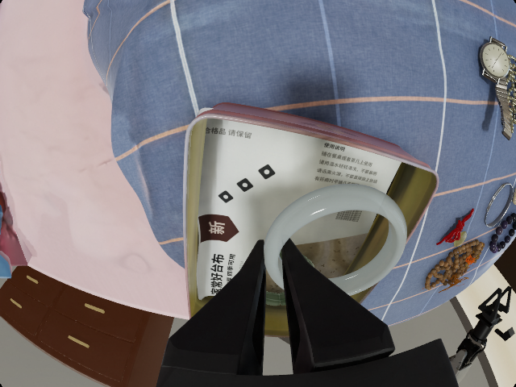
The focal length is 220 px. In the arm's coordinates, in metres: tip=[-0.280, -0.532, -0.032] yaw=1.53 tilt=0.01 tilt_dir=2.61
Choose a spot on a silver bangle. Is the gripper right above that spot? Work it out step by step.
Silver bangle: pixel (498, 219)
Where the gripper would land: (269, 194)
Offset right in the image ≈ 0.328 m
Offset up in the image ≈ -0.064 m
Image right, in the arm's axes = (cos(yaw), sin(yaw)) = (cos(1.53), sin(1.53)) = (0.041, 0.999)
Image up, in the arm's axes = (-sin(yaw), cos(yaw)) = (-0.999, 0.041)
Move = offset right * image right + offset up * image up = 0.328 * (0.041, 0.999) + (-0.064) * (-0.999, 0.041) = (0.077, 0.325) m
Target = tip + move = (-0.280, -0.532) + (0.077, 0.325) = (-0.203, -0.207) m
Length of the move = sqrt(0.077^2 + 0.325^2) = 0.334 m
Lined up (within 0.02 m)? 0.334 >= 0.02, so no
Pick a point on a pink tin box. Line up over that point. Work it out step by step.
Pink tin box: pixel (411, 193)
Where the gripper would land: (269, 194)
Offset right in the image ≈ 0.103 m
Offset up in the image ≈ 0.008 m
Image right, in the arm's axes = (cos(yaw), sin(yaw)) = (cos(1.53), sin(1.53)) = (0.041, 0.999)
Image up, in the arm's axes = (-sin(yaw), cos(yaw)) = (-0.999, 0.041)
Move = offset right * image right + offset up * image up = 0.103 * (0.041, 0.999) + 0.008 * (-0.999, 0.041) = (-0.004, 0.103) m
Target = tip + move = (-0.280, -0.532) + (-0.004, 0.103) = (-0.284, -0.429) m
Length of the move = sqrt((-0.004)^2 + 0.103^2) = 0.103 m
Lined up to begin with (within 0.02 m)? 0.103 >= 0.02, so no
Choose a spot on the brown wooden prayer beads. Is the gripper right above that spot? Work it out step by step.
Brown wooden prayer beads: pixel (448, 264)
Where the gripper would land: (269, 194)
Offset right in the image ≈ 0.238 m
Offset up in the image ≈ -0.122 m
Image right, in the arm's axes = (cos(yaw), sin(yaw)) = (cos(1.53), sin(1.53)) = (0.041, 0.999)
Image up, in the arm's axes = (-sin(yaw), cos(yaw)) = (-0.999, 0.041)
Move = offset right * image right + offset up * image up = 0.238 * (0.041, 0.999) + (-0.122) * (-0.999, 0.041) = (0.132, 0.233) m
Target = tip + move = (-0.280, -0.532) + (0.132, 0.233) = (-0.148, -0.299) m
Length of the move = sqrt(0.132^2 + 0.233^2) = 0.268 m
Lined up (within 0.02 m)? 0.268 >= 0.02, so no
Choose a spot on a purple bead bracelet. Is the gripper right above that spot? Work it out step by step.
Purple bead bracelet: pixel (504, 224)
Where the gripper would land: (269, 194)
Offset right in the image ≈ 0.347 m
Offset up in the image ≈ -0.072 m
Image right, in the arm's axes = (cos(yaw), sin(yaw)) = (cos(1.53), sin(1.53)) = (0.041, 0.999)
Image up, in the arm's axes = (-sin(yaw), cos(yaw)) = (-0.999, 0.041)
Move = offset right * image right + offset up * image up = 0.347 * (0.041, 0.999) + (-0.072) * (-0.999, 0.041) = (0.086, 0.344) m
Target = tip + move = (-0.280, -0.532) + (0.086, 0.344) = (-0.194, -0.188) m
Length of the move = sqrt(0.086^2 + 0.344^2) = 0.355 m
Lined up (within 0.02 m)? 0.355 >= 0.02, so no
